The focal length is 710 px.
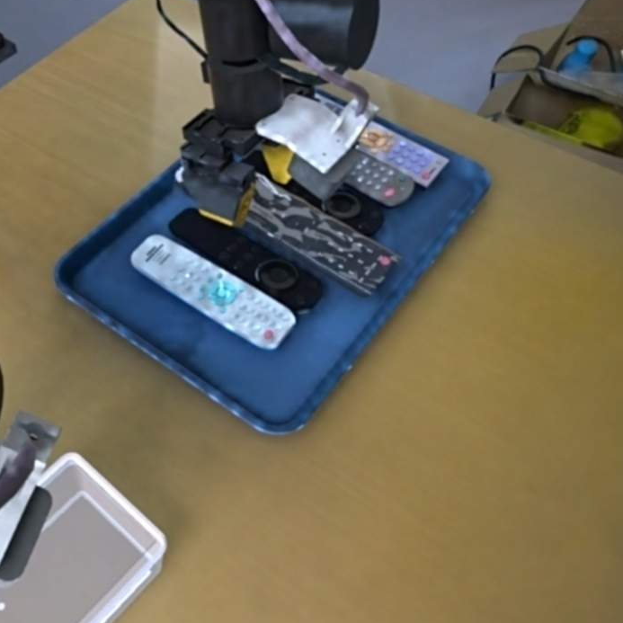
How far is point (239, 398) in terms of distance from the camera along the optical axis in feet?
1.839

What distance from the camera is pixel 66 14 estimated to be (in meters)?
2.129

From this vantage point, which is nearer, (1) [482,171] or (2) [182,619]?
(2) [182,619]

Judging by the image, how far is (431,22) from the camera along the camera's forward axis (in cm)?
229.1

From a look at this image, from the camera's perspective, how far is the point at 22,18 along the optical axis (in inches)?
82.49

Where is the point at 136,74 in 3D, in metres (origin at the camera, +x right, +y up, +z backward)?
(-0.200, 0.271, -0.792)

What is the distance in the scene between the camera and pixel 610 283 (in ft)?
2.245

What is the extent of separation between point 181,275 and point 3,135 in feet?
0.928

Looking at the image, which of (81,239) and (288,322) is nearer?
(288,322)

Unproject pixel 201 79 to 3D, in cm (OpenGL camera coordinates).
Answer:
(-12.5, 26.3, -79.8)

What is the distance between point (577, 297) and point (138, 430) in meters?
0.403

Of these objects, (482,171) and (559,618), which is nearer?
(559,618)

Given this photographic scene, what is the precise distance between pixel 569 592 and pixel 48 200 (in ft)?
1.778

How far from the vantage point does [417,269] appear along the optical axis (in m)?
0.647

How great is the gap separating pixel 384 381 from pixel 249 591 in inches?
7.86

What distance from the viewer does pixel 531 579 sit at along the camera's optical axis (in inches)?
20.18

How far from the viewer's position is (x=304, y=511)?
20.35 inches

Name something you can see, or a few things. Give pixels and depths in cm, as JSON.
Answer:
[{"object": "white remote", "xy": [193, 273], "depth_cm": 60.2}, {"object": "dark grey remote", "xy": [326, 244], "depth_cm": 63.3}]
